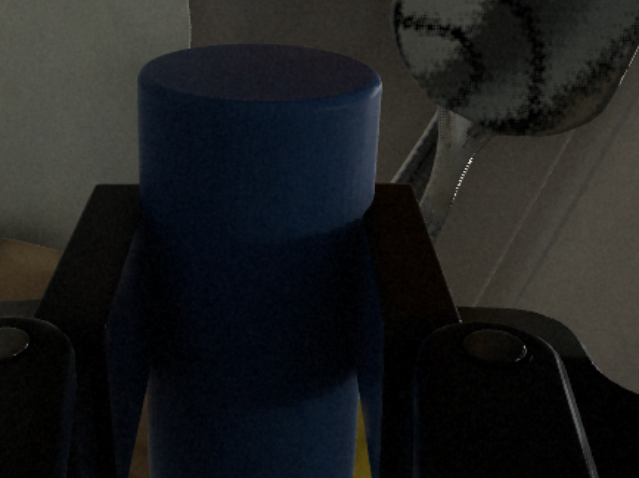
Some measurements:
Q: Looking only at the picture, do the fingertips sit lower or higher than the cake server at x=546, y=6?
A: lower
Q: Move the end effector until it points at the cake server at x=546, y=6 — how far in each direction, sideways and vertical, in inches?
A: 2.1 in right, 0.9 in up
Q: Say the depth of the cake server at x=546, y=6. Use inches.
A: about 6.5 in
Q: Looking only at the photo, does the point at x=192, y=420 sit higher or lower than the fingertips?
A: lower
